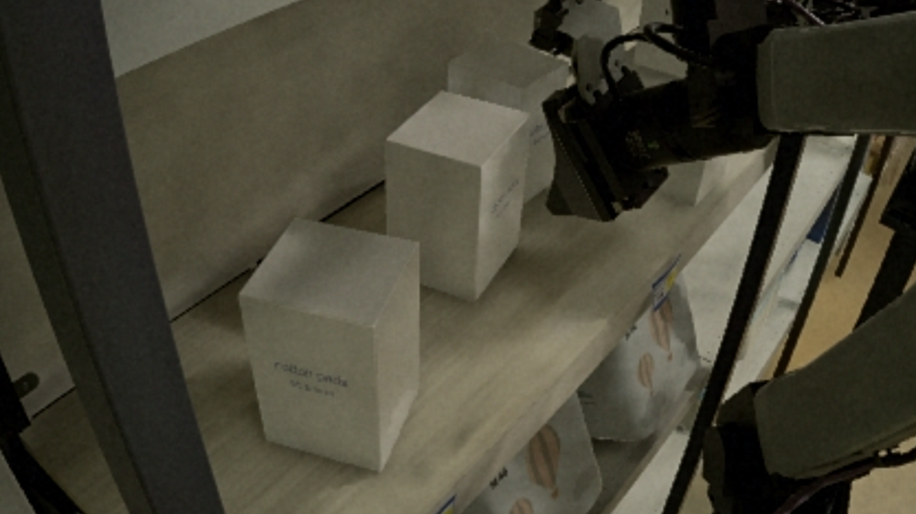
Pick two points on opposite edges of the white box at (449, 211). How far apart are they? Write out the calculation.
Actual size ≈ 17.4 cm
Opposite edges: (441, 289), (461, 97)
Size in pixels = sqrt((461 - 441)^2 + (289 - 97)^2) = 193 px
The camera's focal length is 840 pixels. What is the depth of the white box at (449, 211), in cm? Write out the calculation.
Depth = focal length * actual size / size in pixels = 840 * 17.4 / 193 = 75.7 cm
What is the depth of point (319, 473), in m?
0.603
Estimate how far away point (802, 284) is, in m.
2.250
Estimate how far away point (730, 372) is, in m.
1.259
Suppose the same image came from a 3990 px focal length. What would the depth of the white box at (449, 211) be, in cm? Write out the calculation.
Depth = focal length * actual size / size in pixels = 3990 * 17.4 / 193 = 359.7 cm
